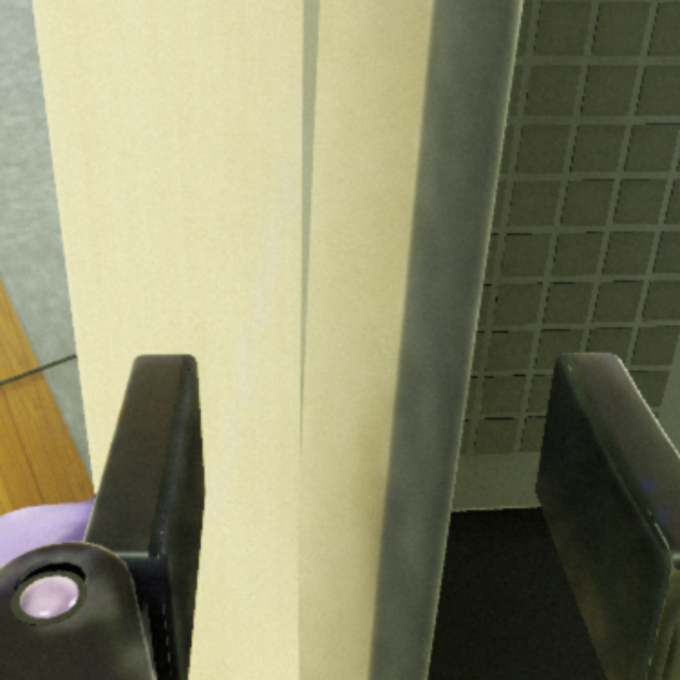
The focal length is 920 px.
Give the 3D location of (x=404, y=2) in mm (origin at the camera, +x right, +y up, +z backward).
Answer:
(5, 26, -72)

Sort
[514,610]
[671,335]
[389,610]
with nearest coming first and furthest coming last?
[389,610] → [671,335] → [514,610]

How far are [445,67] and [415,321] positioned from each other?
0.058 feet

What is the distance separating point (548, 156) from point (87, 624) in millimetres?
271

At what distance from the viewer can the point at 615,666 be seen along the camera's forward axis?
0.295 ft

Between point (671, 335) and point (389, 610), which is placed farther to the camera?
point (671, 335)

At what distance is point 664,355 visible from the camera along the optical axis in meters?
0.354

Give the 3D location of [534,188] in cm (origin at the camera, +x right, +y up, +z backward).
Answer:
(6.5, 5.0, -31.3)

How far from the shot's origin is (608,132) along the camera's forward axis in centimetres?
30.8

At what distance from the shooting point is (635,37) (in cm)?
29.4

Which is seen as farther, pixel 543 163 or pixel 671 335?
pixel 671 335

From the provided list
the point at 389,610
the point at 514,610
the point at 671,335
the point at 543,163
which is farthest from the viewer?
the point at 514,610

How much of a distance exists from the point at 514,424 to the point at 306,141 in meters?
0.142

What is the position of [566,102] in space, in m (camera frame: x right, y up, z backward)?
(0.072, 0.076, -0.301)

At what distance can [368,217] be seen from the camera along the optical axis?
9.7cm

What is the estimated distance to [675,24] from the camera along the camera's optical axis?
295mm

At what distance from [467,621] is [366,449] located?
0.359 meters

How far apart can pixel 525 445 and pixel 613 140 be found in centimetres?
12.1

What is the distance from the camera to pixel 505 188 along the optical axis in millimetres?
311

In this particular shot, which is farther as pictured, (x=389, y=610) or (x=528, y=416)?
(x=528, y=416)

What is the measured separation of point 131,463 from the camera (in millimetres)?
87

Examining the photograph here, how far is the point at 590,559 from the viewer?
9.7 centimetres
